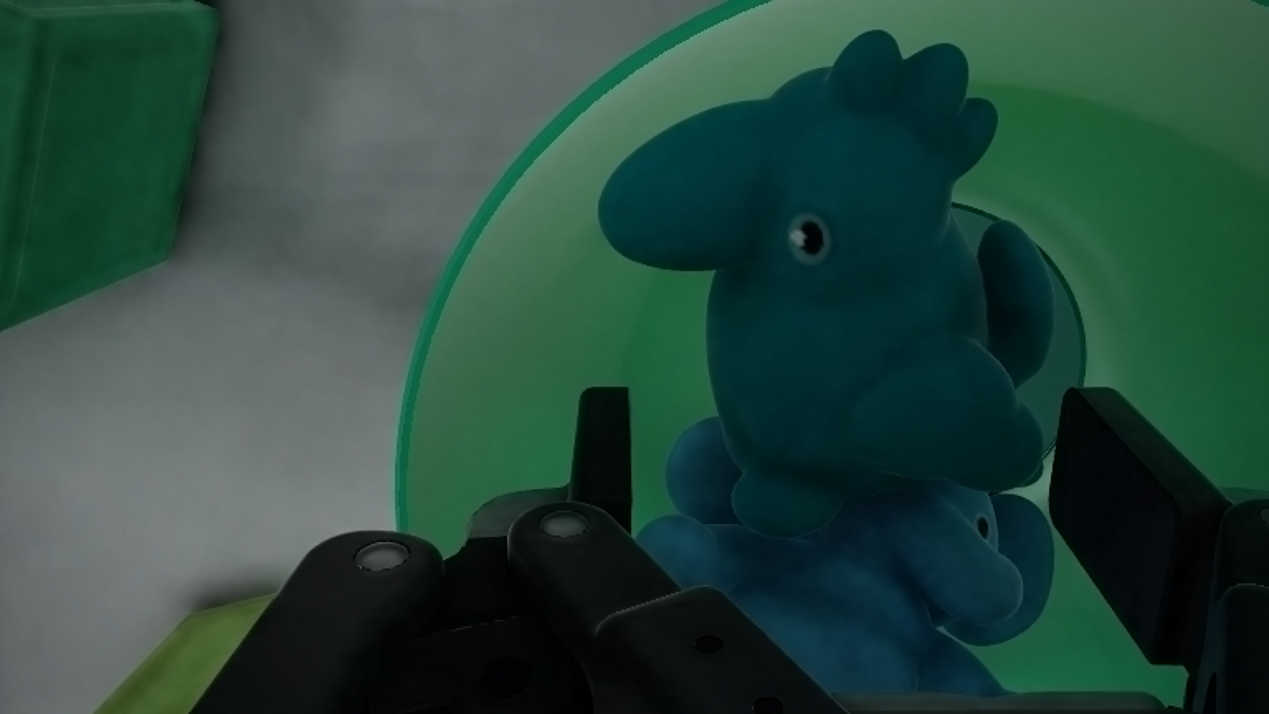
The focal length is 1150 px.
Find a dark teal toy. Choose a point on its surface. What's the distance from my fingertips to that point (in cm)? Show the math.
Where the fingertips would meet: pixel (836, 430), depth ~ 17.2 cm
Dark teal toy: pixel (795, 242), depth ~ 15.5 cm
Ahead = object depth - fingertip depth = 15.5 - 17.2 = -1.7 cm
Right of the fingertips ~ -0.8 cm
Down from the fingertips ~ -2.6 cm
Straight-line distance = sqrt(ahead**2 + right**2 + down**2) = sqrt((-1.7)**2 + (-0.8)**2 + (-2.6)**2) = 3.2 cm
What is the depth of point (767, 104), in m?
0.16
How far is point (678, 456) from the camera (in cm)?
21.2
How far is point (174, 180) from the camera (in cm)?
22.7
